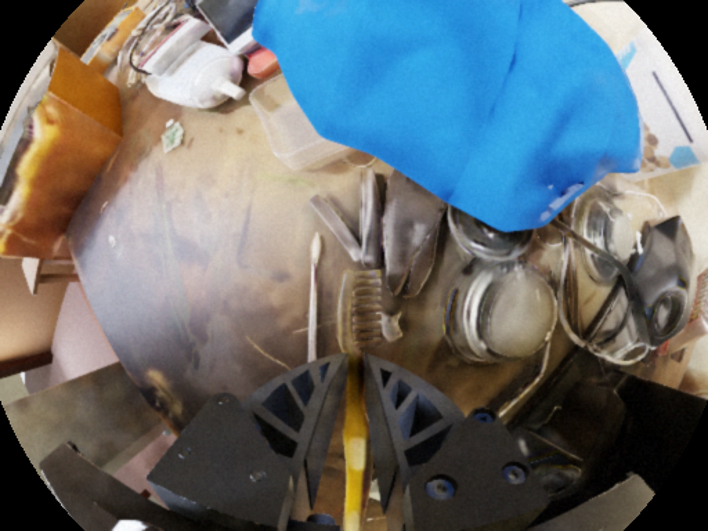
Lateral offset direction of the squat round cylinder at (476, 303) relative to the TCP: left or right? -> Right
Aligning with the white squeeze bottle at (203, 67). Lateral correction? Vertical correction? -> 0.102 m to the left / 0.179 m up
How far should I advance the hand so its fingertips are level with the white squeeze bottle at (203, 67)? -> 0.029 m
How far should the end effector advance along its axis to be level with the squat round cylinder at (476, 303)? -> 0.015 m
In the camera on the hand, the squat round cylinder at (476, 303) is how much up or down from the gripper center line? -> 0.029 m up
